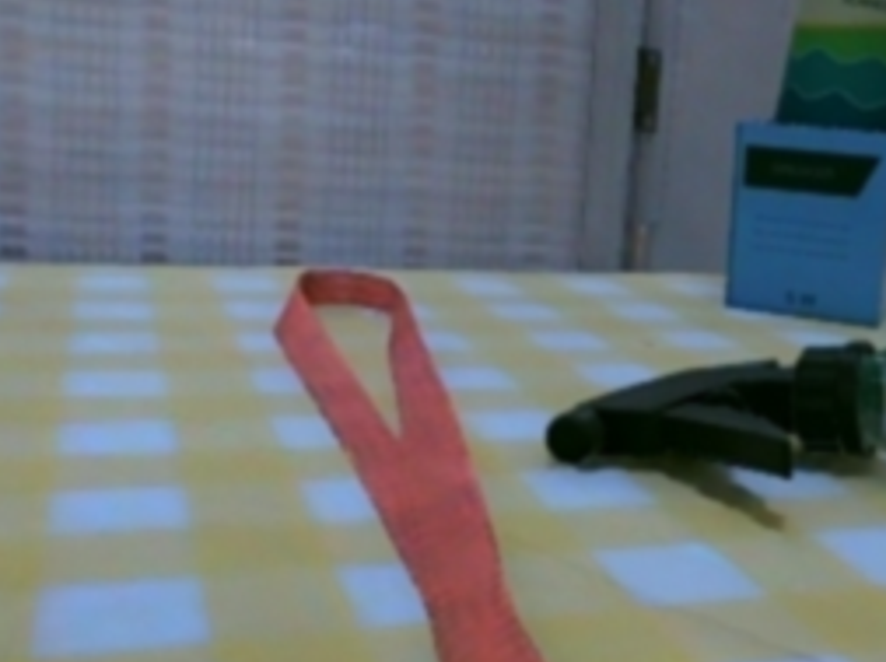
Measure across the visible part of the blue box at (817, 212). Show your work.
Physical span ≈ 8.2 cm
Endpoints: (807, 318), (826, 129)
Apparent span = sqrt((826 - 807)^2 + (318 - 129)^2) = 190 px
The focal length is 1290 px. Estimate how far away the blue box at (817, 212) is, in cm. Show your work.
Distance = focal length * physical span / apparent span = 1290 * 8.2 / 190 = 55.7 cm
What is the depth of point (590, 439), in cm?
32.5
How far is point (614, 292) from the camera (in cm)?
60.2
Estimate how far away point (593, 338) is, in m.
0.49
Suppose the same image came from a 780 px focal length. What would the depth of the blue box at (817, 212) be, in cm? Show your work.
Distance = focal length * physical span / apparent span = 780 * 8.2 / 190 = 33.7 cm
